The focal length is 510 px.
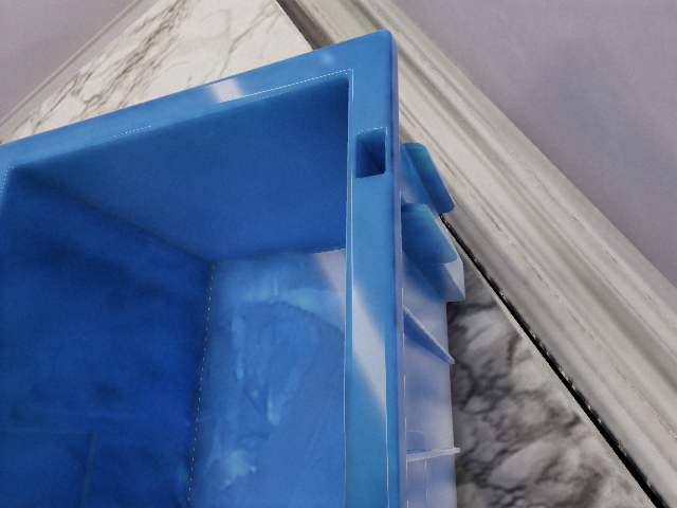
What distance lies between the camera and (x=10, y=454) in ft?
0.555

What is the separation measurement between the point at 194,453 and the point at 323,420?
69mm

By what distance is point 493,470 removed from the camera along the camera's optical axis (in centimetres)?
19.3

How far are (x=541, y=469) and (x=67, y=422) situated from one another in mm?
174

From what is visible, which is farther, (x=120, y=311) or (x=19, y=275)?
(x=120, y=311)

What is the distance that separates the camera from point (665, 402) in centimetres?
21.2

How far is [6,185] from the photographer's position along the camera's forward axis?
0.588 feet

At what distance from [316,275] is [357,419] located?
0.481 feet

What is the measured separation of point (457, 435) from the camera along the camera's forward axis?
0.202 meters

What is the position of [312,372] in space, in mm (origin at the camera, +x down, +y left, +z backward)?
(53, 12, -232)

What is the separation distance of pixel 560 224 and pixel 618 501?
13.1cm

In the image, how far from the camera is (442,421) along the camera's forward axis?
0.609 feet

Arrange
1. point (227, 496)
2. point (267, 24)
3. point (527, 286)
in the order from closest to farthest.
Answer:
1. point (227, 496)
2. point (527, 286)
3. point (267, 24)

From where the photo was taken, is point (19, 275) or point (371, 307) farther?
point (19, 275)

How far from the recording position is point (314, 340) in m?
0.236

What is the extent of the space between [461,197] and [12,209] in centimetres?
21.2

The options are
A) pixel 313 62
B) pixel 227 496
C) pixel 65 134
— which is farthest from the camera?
pixel 227 496

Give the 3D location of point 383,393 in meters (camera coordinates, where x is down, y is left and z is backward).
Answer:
(0.028, -0.009, -0.102)

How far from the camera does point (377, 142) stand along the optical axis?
12.8cm

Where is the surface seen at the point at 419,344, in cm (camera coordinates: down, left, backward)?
(2.9, -2.6, -16.6)

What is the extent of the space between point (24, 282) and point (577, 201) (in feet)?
0.787

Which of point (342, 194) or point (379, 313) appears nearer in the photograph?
point (379, 313)

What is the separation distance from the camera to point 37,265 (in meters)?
0.186
